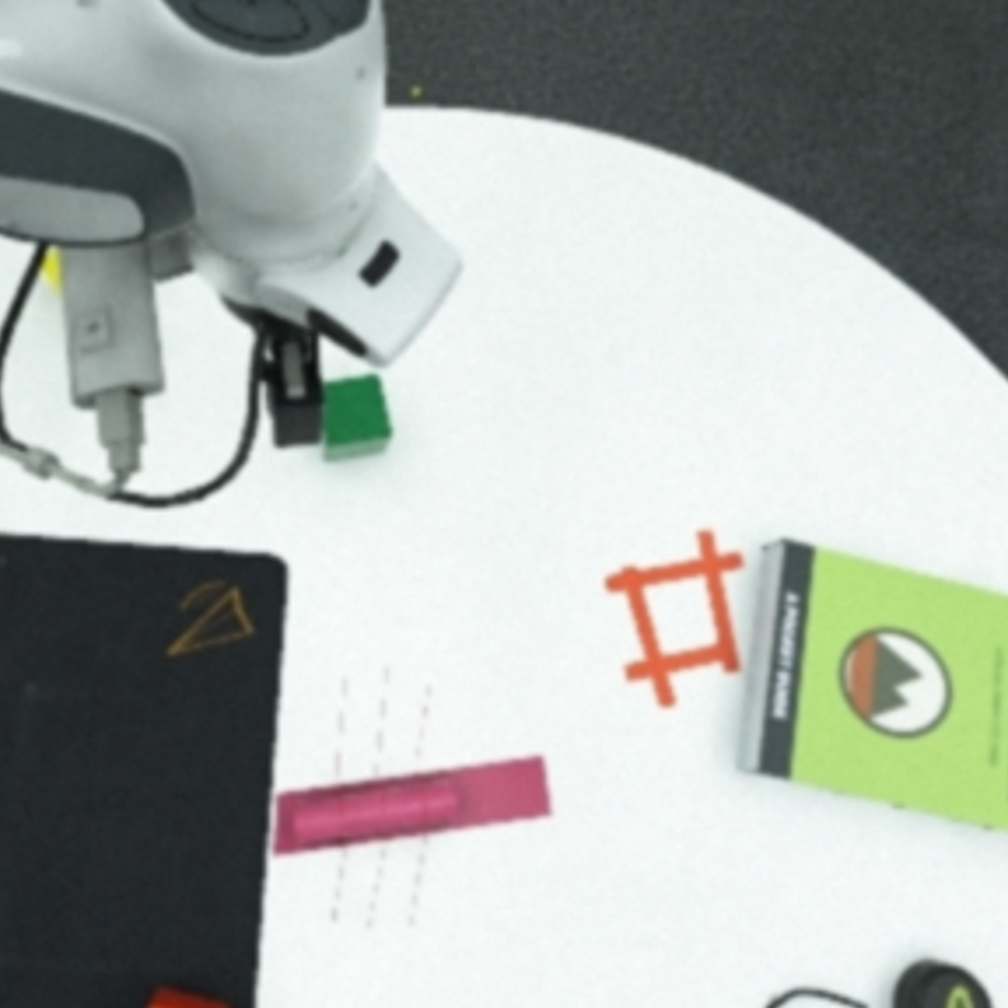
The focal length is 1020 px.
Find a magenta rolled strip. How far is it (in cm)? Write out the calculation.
Pixel: (418, 799)
Edge pixels: (273, 827), (545, 779)
Apparent span = √((545 - 273)² + (827 - 779)²) = 276 px
Real span ≈ 19.5 cm
Distance = focal length · real span / apparent span = 1020 · 19.5 / 276 = 72.1 cm
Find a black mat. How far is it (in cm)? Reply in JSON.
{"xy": [19, 729], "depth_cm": 69.9}
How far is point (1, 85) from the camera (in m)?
0.331
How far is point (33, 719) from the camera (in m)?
0.702
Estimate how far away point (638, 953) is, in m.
0.715
